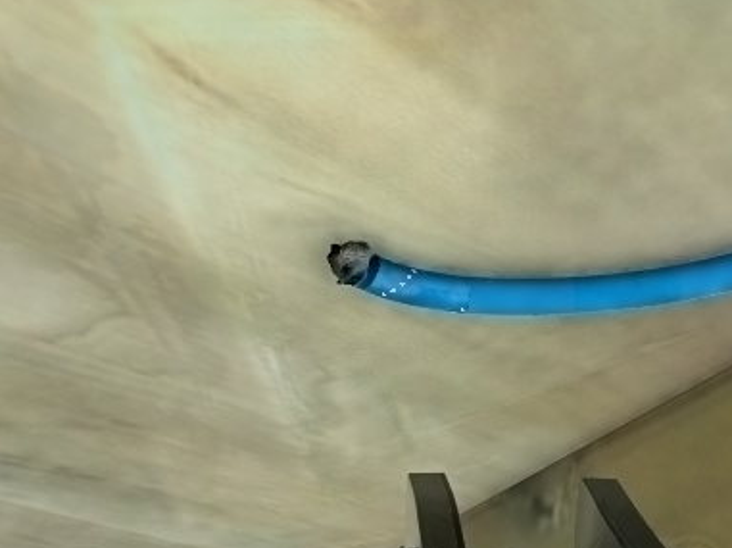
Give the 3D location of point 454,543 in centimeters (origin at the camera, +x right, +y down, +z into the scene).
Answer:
(1.4, 4.2, 13.5)

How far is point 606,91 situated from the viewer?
24.1 centimetres

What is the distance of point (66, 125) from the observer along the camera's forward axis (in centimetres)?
23.9

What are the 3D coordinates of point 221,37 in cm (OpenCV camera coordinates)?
(-3.6, -5.9, 22.1)

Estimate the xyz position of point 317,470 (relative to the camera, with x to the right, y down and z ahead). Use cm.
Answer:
(-2.2, 8.9, 39.6)

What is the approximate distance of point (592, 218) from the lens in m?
0.28

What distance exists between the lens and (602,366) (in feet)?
1.13

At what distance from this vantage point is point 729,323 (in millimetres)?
327

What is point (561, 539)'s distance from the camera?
0.38 metres

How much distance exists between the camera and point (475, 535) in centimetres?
42.1

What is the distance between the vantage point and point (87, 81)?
0.23 meters

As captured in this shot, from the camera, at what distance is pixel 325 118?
0.796 ft
